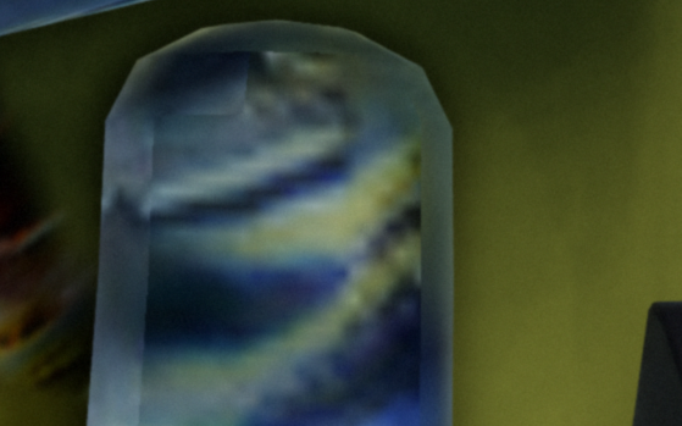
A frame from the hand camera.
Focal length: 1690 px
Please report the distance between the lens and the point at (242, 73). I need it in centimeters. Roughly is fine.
Estimated at 15 cm.
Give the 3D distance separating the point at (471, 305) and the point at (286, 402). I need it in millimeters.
It comes to 43 mm.
